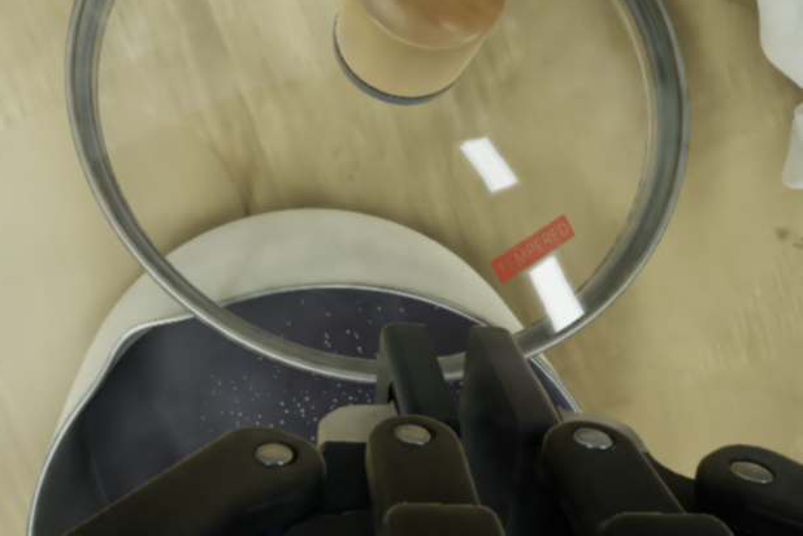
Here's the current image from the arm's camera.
Report fingertip-to-spot at <758, 115> range. [inches] Answer in a sentence. -> From the fingertips, the distance to the spot at <758, 115> comes to 8.3 in.
